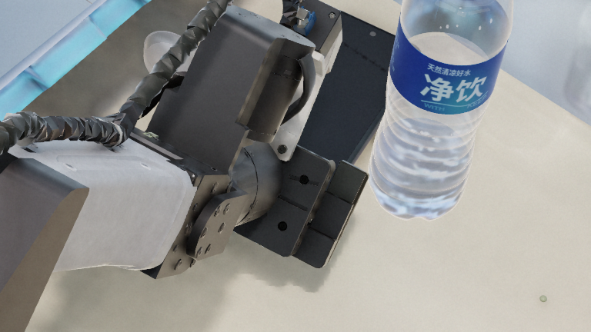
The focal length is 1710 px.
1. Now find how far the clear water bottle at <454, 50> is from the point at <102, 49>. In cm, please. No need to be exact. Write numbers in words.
thirty-one centimetres
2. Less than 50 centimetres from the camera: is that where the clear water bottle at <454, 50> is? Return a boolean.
false
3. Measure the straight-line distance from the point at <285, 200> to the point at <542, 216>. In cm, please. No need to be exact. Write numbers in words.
twenty-one centimetres
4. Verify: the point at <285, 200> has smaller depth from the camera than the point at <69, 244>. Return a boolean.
false
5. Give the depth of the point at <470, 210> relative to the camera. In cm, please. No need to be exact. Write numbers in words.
one hundred fourteen centimetres
